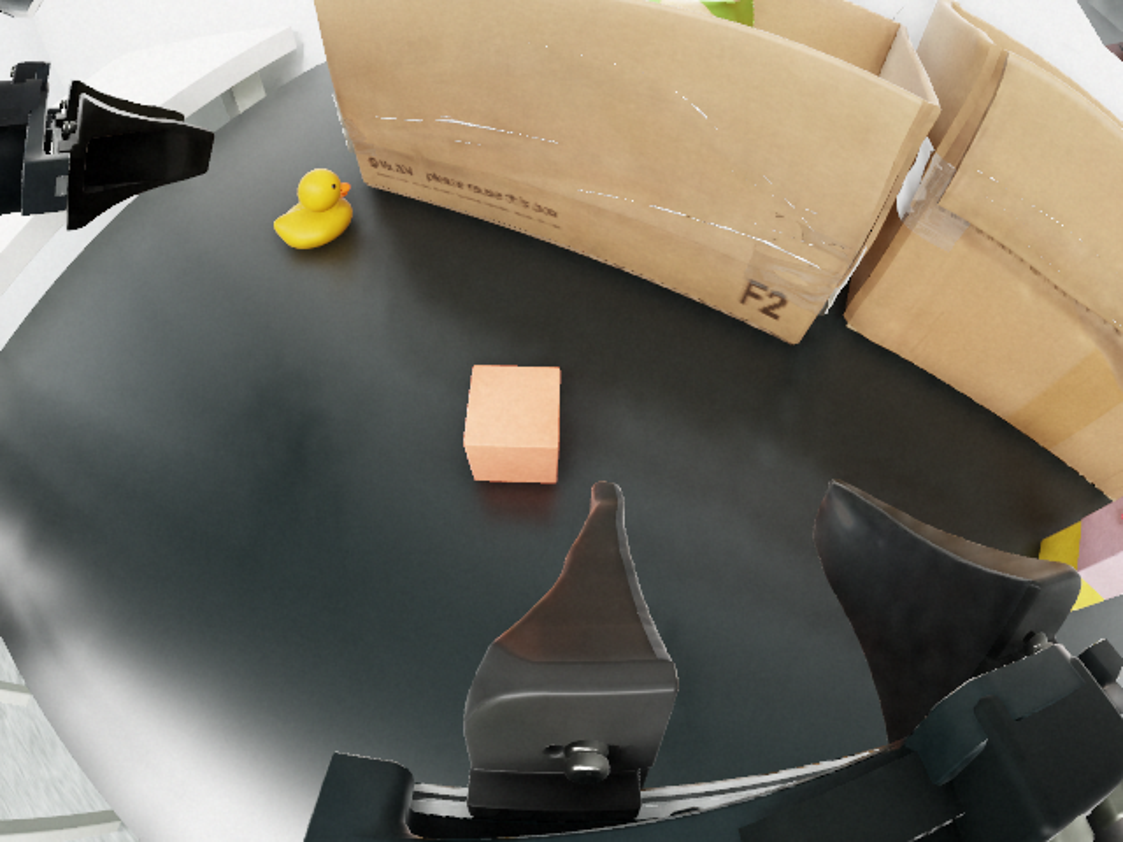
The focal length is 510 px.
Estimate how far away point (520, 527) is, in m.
0.20
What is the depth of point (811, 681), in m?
0.17
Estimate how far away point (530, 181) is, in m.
0.24
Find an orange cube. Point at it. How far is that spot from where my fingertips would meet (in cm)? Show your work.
Where the fingertips would meet: at (726, 513), depth ≈ 12.2 cm
Orange cube: at (504, 430), depth ≈ 18.2 cm
Forward = object depth − fingertip depth = 18.2 − 12.2 = 6.0 cm
Right of the fingertips ≈ -6.3 cm
Down from the fingertips ≈ -2.0 cm
Distance = √(forward² + right² + down²) = √(6.0² + (-6.3)² + (-2.0)²) = 8.9 cm
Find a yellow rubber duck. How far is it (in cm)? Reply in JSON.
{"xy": [306, 223], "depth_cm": 26.9}
